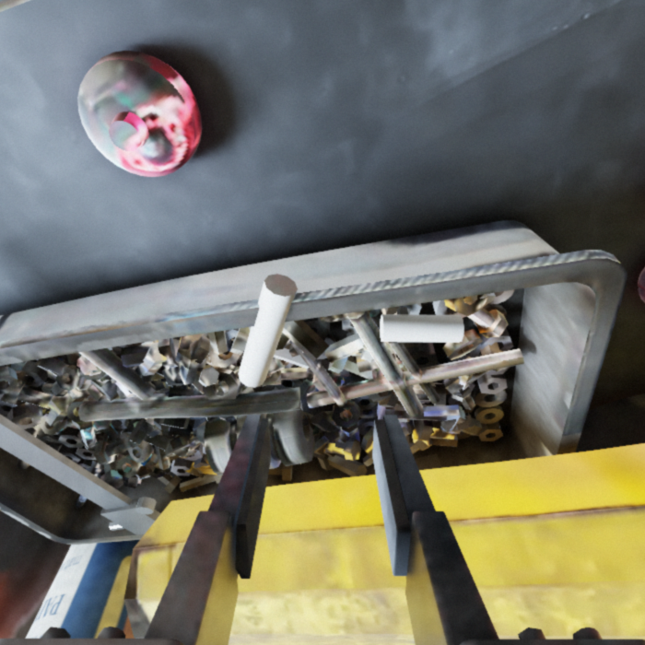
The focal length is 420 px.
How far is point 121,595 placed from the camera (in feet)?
1.038

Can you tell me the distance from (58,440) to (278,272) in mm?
218

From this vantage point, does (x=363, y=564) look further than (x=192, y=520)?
No

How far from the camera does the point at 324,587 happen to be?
19.6cm

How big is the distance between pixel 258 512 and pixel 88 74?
0.148 metres

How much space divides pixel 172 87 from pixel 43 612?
0.394 m

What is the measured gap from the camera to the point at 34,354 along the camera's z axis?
17.7 cm

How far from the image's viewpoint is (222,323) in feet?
0.529

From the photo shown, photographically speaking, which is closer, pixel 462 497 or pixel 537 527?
pixel 537 527

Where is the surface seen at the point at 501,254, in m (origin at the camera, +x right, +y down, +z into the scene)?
(0.071, -0.027, 0.164)

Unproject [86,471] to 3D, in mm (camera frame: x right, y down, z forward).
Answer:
(-145, 91, 259)

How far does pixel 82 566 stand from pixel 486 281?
0.380 m

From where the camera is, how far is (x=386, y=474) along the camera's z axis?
0.107m

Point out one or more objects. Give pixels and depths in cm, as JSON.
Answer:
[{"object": "white chalk stick", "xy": [275, 312], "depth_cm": 15.2}, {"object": "round disc", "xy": [153, 120], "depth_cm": 14.1}, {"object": "long metal bar", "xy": [205, 409], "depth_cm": 23.4}]

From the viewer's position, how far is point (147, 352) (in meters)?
0.216

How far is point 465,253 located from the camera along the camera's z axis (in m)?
0.170

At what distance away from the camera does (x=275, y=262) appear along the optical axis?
0.200m

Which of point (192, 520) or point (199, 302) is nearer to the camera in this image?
point (199, 302)
